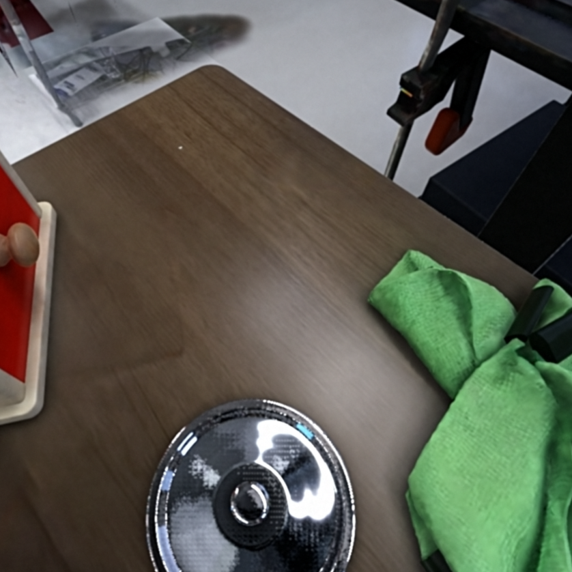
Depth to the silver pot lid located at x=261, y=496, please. 7.8in
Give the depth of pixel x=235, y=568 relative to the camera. 7.6in
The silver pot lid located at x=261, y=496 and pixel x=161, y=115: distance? 11.7in
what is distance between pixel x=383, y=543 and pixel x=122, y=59 72.7in
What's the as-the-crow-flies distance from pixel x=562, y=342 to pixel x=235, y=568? 7.3in
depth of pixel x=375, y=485 8.4in
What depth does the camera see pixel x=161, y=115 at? 13.6in
